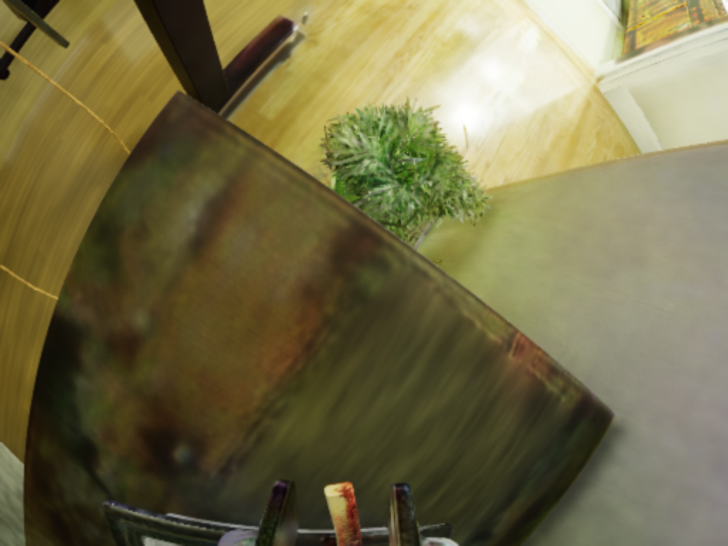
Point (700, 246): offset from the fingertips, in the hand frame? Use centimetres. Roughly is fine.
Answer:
right by 31 cm, up by 10 cm, forward by 8 cm
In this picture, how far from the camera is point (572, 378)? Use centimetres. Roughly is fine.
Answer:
around 16 cm
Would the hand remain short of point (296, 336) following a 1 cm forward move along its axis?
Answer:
yes
